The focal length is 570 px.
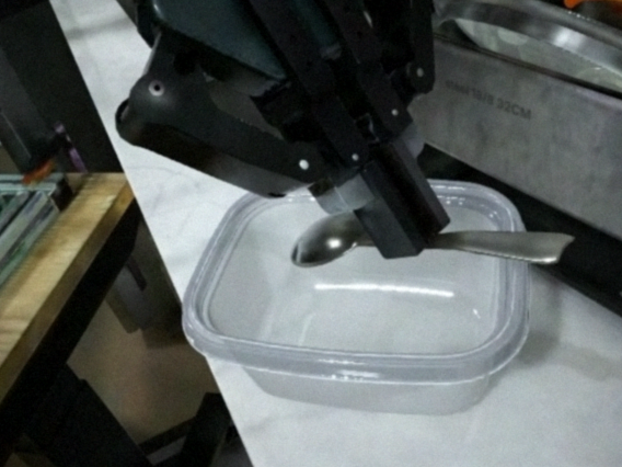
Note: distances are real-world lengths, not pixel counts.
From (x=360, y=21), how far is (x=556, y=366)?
0.20m

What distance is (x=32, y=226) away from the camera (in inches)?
29.59

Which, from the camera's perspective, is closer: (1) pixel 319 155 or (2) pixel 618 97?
(1) pixel 319 155

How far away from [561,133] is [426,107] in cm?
8.3

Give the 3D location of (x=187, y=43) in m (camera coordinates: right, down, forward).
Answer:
(-0.035, -0.055, 0.167)

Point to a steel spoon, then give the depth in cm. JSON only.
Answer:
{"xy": [493, 246], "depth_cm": 17.2}

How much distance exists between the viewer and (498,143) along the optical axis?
0.897ft

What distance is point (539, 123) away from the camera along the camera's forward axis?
24.7 cm

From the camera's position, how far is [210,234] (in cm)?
40.4

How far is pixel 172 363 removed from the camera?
1530mm

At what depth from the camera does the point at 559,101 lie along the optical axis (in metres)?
0.23

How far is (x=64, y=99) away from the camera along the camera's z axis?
3.711 feet

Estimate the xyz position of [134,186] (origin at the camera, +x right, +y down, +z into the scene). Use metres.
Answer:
(-0.141, -0.037, 0.465)

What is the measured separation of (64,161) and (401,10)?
1.14 meters

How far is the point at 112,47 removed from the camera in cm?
69.3

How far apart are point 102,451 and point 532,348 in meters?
0.70

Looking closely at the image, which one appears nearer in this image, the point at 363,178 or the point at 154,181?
the point at 363,178

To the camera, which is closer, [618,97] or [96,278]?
[618,97]
